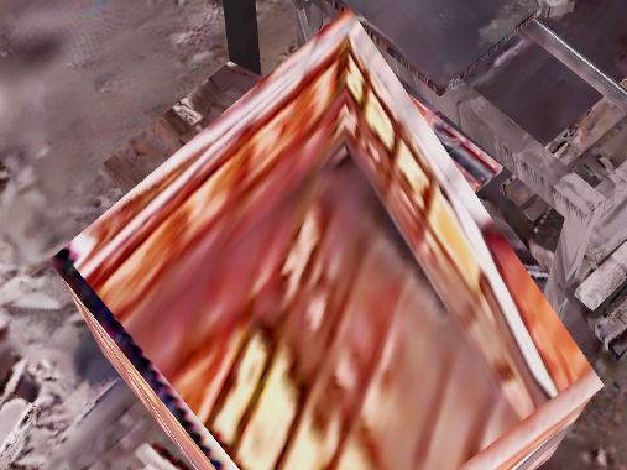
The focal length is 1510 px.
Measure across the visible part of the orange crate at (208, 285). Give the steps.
True size ≈ 55.4 cm
Edge pixels: (162, 426), (484, 209)
Size in the image = √((484 − 162)² + (426 − 209)²) = 388 px
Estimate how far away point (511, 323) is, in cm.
217.8
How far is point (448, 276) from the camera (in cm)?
234.9
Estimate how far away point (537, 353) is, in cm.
213.1
